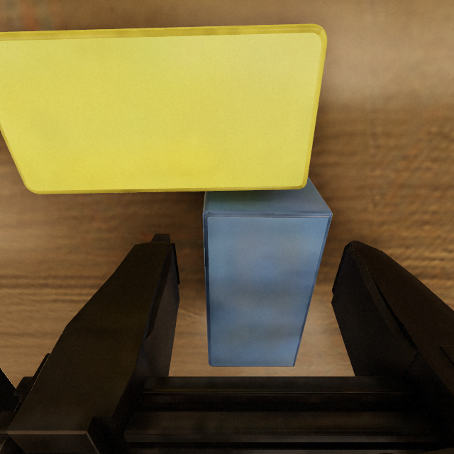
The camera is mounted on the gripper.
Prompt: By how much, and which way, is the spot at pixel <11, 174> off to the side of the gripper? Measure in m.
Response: Approximately 0.078 m to the left.

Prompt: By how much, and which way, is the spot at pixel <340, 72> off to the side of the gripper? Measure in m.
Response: Approximately 0.020 m to the right.

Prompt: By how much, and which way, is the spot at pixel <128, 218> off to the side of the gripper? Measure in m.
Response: Approximately 0.044 m to the left.

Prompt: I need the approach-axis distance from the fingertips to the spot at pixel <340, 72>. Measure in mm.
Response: Looks like 15 mm.

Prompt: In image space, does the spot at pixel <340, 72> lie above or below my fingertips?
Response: In the 2D image, the spot at pixel <340, 72> is above the fingertips.

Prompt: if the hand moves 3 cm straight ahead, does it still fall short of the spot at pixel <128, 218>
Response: No.

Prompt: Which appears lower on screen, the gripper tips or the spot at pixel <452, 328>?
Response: The spot at pixel <452, 328> is lower in the picture.

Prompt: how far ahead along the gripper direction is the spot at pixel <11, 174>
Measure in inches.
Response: Close to 0.6 in.

